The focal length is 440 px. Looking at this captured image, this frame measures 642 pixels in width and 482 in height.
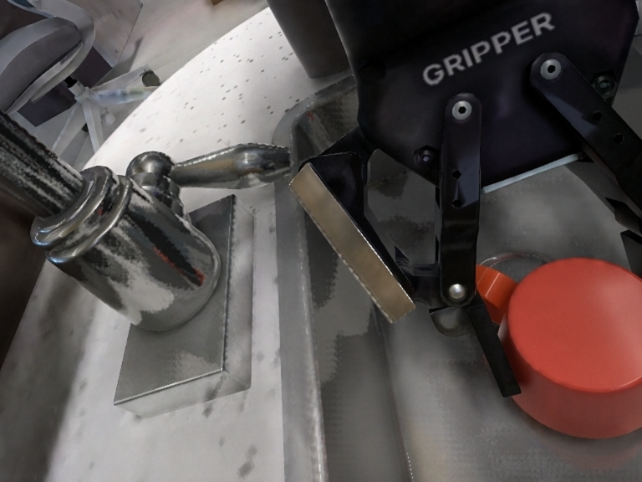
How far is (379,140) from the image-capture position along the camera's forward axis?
0.139m

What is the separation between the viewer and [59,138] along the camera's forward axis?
1.697 metres

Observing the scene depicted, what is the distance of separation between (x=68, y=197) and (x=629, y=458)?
21.3 centimetres

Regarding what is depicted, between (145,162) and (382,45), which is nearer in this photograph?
(382,45)

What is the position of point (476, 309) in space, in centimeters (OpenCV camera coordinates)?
(5.1, 2.3, 14.6)

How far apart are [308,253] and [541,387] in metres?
0.101

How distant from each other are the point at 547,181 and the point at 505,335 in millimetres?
124

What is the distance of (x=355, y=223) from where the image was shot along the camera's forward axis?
0.142 m

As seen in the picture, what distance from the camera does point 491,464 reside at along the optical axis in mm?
176

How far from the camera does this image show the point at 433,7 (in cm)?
10.9

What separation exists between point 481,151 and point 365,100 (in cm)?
3.8

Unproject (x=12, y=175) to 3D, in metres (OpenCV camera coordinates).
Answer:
(-0.089, -0.019, 0.128)

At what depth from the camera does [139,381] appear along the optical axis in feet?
0.548

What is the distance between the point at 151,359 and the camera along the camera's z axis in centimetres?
17.1

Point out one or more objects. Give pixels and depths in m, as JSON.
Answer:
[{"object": "tap lever", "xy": [242, 167], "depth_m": 0.194}, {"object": "faucet", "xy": [33, 173], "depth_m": 0.131}, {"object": "chair", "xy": [52, 40], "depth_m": 1.363}]

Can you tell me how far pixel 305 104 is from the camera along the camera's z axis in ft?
0.854

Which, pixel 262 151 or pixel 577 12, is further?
pixel 262 151
